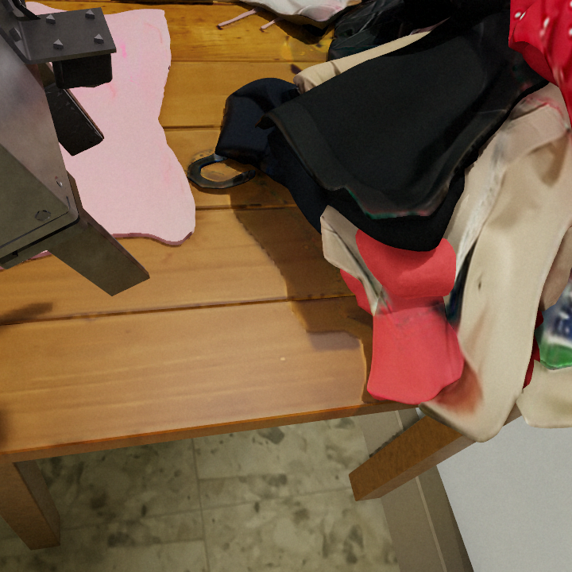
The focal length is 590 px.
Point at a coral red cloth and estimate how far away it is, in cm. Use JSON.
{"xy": [419, 318], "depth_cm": 45.0}
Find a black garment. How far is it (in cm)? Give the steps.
Location: (389, 168)
Opposite edges: (325, 194), (540, 75)
Span in pixels = sqrt((540 - 325)^2 + (194 - 75)^2) = 246 px
Physical span ≈ 16.7 cm
Distance from the camera = focal length * physical span / span in pixels = 590 * 16.7 / 246 = 40.1 cm
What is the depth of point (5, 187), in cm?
18.3
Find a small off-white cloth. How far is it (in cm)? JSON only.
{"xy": [336, 239], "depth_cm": 45.5}
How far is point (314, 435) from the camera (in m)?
1.249
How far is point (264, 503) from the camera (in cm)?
116.6
